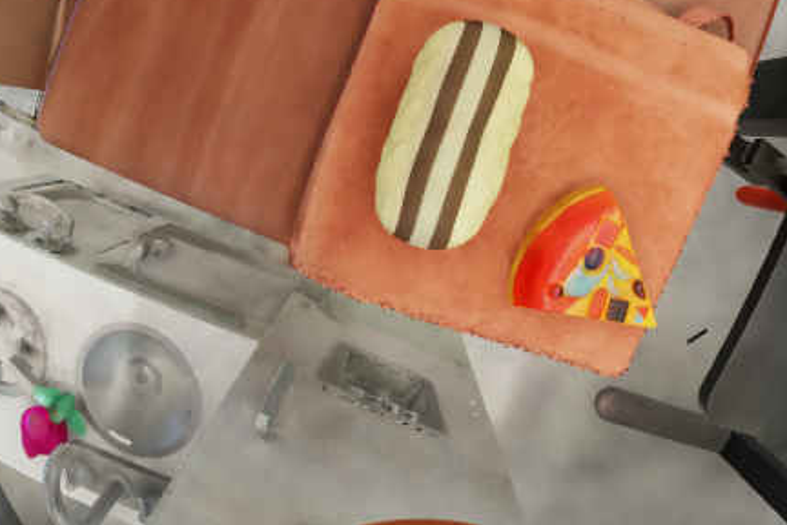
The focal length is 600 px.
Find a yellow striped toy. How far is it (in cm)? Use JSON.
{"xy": [454, 152], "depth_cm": 20.4}
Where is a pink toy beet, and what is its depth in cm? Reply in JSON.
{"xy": [48, 427], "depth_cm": 54.2}
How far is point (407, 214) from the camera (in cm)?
21.0
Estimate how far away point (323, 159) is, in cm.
24.6
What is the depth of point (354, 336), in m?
0.681
